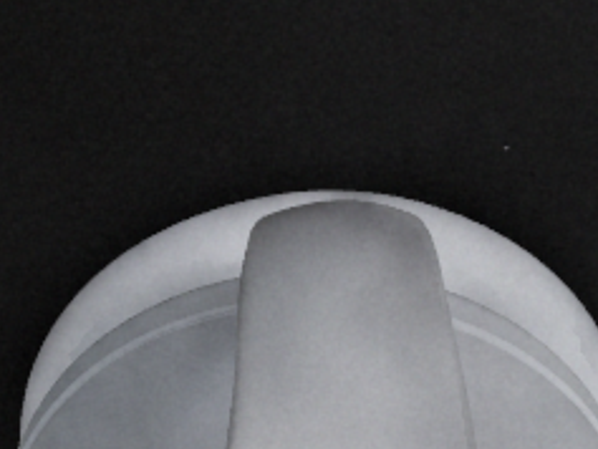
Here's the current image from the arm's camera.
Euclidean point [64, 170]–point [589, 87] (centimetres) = 10.9
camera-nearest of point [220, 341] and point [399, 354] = point [399, 354]
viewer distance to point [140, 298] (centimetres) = 31.5
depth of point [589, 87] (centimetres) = 30.9
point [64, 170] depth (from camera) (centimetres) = 31.9
